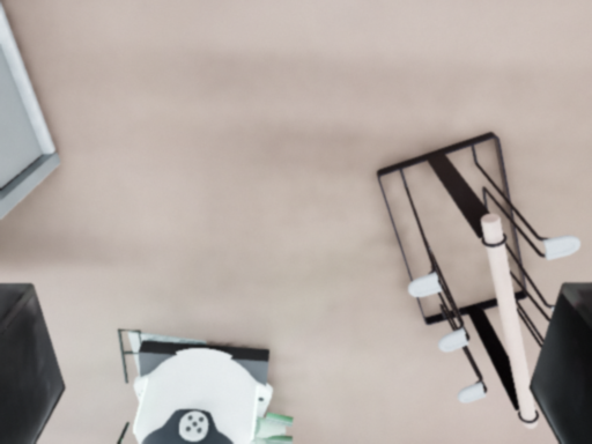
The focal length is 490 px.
**Question:** Is it the cup holder at (512, 363) or the surface at (73, 134) that's farther from the camera?
**Answer:** surface at (73, 134)

**Question:** Is the surface at (291, 324) less than 0.3 meters out from the lens? Write 1 for yes and 0 for no.
**Answer:** 0

**Question:** At what distance from the camera does the surface at (577, 300) appear? [m] Digits only.
**Answer:** 0.059

**Question:** Would you say the surface at (549, 350) sits under 0.15 meters away from the camera? Write 1 for yes and 0 for no.
**Answer:** 1

**Question:** How far off is the surface at (212, 308) from whoever took this picture? [m] Digits only.
**Answer:** 0.634

**Question:** Please determine how far apart the surface at (212, 308) and the cup holder at (512, 363) are. [m] Digits only.
**Answer:** 0.363

